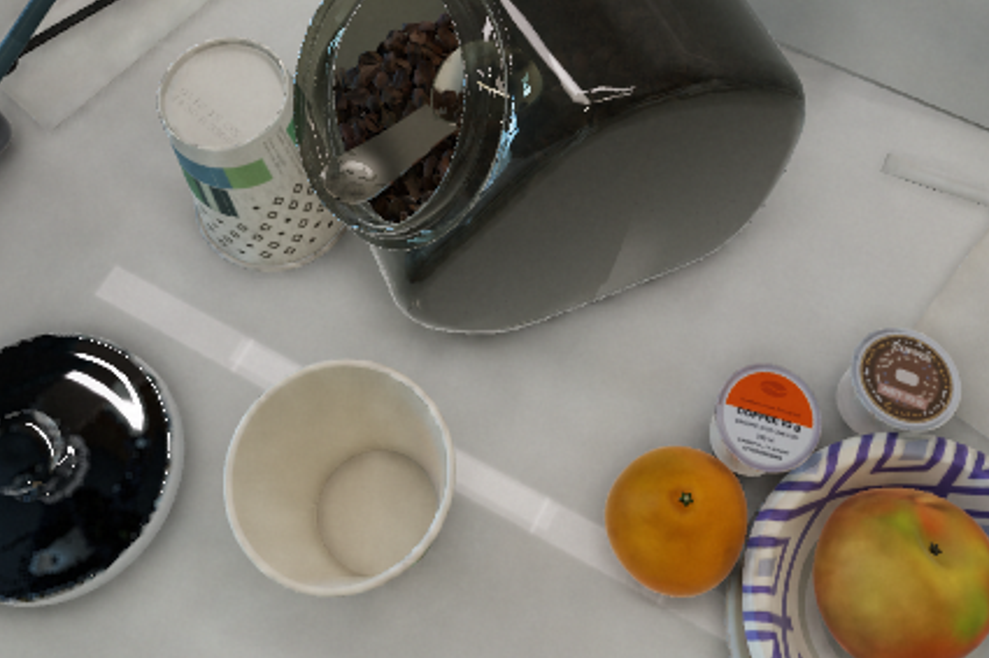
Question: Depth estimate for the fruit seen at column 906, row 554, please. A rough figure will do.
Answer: About 17 inches.

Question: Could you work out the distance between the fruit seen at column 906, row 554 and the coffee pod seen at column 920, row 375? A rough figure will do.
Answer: About 3 inches.

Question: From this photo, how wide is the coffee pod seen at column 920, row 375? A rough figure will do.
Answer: About 2 inches.

